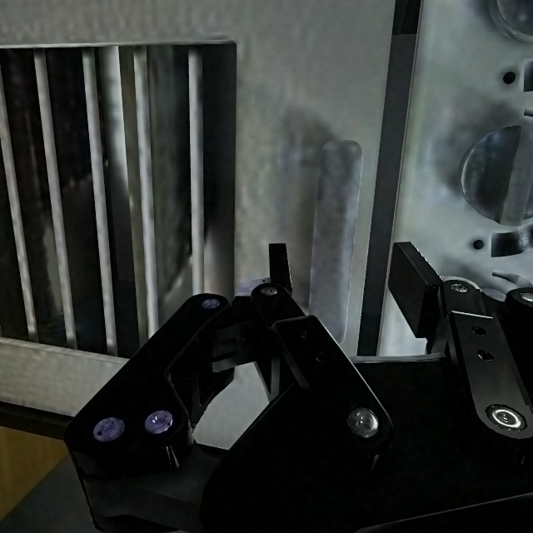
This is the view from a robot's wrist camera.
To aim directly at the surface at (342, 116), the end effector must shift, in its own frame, up.
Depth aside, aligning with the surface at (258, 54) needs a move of 1.3 inches to the left and 3.1 inches up.
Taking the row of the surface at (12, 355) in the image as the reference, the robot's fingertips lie above it.
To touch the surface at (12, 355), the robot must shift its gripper 8.1 inches to the left, 4.2 inches down and 3.1 inches forward.
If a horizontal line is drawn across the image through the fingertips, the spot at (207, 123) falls above it.
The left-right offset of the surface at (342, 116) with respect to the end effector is 0.3 inches to the right.
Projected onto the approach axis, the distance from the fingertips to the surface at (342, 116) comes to 1.9 inches.
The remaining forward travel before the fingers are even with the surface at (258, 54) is 2.5 inches.
